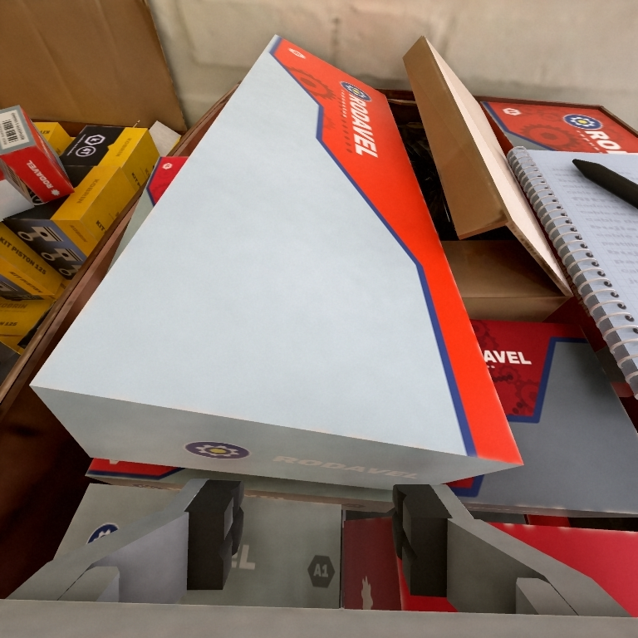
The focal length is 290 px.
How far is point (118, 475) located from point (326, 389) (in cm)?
12.2

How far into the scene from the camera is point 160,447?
83 millimetres

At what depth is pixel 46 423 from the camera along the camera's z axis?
0.127 meters

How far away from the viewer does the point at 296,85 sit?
213 mm

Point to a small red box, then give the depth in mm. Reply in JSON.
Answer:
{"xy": [47, 176], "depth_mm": 221}

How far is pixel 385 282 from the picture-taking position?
0.114m

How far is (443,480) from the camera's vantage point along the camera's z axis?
0.108 meters

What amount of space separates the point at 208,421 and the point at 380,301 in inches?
2.72

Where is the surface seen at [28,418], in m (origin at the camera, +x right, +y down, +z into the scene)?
(-0.119, 0.041, 0.119)

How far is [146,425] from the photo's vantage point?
68mm

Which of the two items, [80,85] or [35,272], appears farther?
[80,85]

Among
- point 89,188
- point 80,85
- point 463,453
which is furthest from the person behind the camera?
point 80,85

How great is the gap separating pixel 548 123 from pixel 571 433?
30.1cm

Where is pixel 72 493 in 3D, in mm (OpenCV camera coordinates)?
(-118, 84, 140)

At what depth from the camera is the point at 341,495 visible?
0.415 ft

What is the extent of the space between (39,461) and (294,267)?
0.138 m

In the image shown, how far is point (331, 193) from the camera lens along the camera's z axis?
0.139 metres

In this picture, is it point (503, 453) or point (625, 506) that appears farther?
point (625, 506)
